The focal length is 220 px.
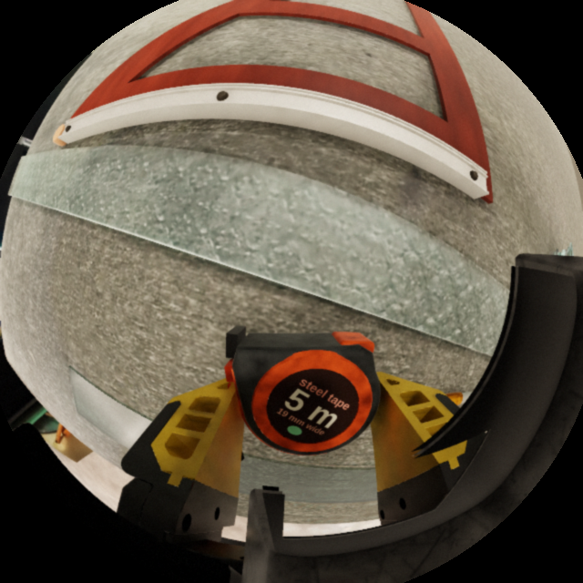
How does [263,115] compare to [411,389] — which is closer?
[411,389]

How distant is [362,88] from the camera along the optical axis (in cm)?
10.8

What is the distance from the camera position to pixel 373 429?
0.086 meters

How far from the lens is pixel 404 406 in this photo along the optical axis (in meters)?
0.067

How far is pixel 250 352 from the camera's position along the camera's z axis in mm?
80

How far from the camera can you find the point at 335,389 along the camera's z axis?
0.260 feet

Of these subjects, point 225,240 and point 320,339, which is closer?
point 320,339

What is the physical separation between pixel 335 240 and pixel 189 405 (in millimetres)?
114

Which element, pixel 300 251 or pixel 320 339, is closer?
pixel 320 339

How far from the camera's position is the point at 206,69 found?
0.100m

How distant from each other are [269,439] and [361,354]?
0.183ft

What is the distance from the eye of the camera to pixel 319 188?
12.1 centimetres

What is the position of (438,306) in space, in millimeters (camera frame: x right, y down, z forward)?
(107, 11, 131)

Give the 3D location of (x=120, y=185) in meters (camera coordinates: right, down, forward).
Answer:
(-0.130, -0.081, 0.113)

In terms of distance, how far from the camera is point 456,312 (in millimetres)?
132

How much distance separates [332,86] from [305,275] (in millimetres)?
146

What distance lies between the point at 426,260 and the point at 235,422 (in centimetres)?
14.9
